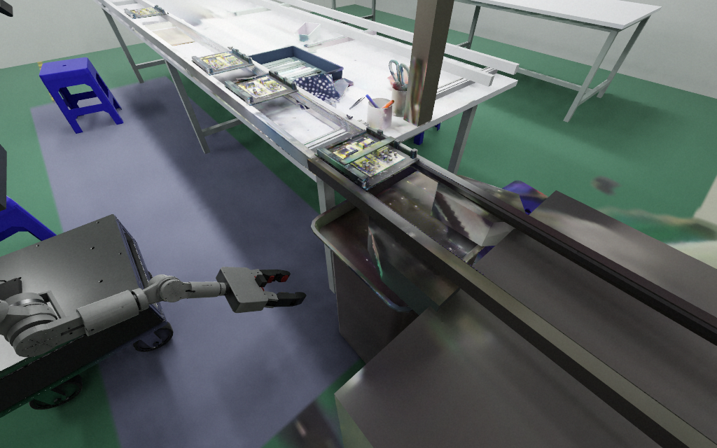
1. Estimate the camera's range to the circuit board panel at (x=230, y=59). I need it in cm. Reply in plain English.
Somewhere near 131.9cm.
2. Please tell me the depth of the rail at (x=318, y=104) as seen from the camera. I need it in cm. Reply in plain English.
Looks like 107.0cm.
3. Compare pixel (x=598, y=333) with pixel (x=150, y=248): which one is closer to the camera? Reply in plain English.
It's pixel (x=598, y=333).
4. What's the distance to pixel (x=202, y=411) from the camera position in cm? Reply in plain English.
Close to 111.6cm.
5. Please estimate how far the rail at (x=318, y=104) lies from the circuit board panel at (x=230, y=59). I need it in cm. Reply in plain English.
About 57.6cm apart.
